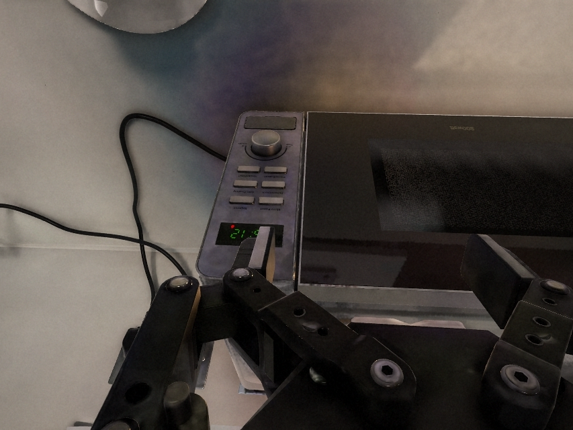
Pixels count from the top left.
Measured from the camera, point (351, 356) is seven centimetres away.
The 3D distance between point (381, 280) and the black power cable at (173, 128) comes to thirty-four centimetres.
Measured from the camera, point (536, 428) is six centimetres away.
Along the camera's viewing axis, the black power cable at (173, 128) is forty-six centimetres out.
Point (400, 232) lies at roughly twenty-eight centimetres from the camera.
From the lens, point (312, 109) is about forty-three centimetres away.
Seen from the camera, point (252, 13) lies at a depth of thirty-five centimetres.
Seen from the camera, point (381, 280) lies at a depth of twenty-five centimetres.
